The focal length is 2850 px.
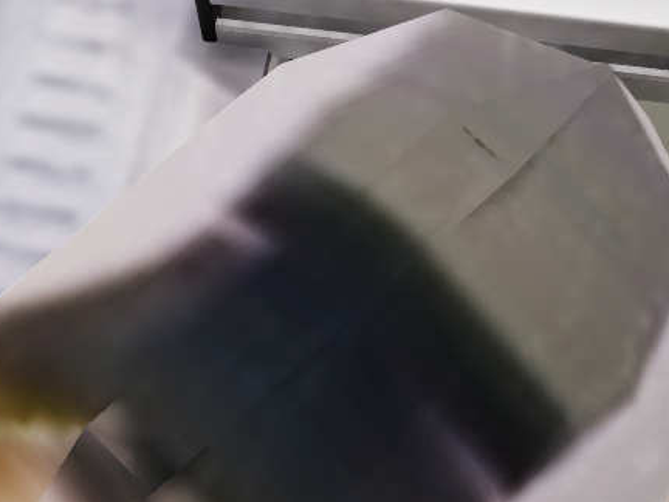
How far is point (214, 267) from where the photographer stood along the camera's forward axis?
42.8 cm

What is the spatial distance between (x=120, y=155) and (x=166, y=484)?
0.222 meters

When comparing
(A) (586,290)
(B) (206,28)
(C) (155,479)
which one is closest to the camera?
(C) (155,479)

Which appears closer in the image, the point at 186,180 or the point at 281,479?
the point at 281,479

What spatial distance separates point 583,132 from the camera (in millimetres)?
446

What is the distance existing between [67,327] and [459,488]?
63 millimetres

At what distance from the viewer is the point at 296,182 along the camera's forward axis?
17.15 inches

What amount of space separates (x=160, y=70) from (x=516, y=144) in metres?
0.210

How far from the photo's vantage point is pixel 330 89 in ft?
1.472

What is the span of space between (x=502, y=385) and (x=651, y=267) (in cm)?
3.2

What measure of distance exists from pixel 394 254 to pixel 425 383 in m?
0.020

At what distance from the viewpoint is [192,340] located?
1.372 ft

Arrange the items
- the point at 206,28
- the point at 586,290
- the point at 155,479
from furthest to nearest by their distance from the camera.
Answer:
the point at 206,28
the point at 586,290
the point at 155,479

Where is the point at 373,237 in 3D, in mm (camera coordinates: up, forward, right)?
(2, 427, 6)

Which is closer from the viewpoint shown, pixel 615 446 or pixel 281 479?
pixel 281 479

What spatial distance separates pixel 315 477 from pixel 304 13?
22.1 cm

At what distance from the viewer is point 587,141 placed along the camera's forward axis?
445 mm

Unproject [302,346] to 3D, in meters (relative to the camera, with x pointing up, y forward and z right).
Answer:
(-0.014, 0.418, -0.005)

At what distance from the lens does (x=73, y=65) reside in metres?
0.636

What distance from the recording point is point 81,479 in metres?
0.410

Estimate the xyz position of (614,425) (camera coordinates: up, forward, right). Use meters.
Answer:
(-0.027, 0.438, 0.043)

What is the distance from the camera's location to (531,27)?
607mm

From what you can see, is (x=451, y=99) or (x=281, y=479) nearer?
(x=281, y=479)
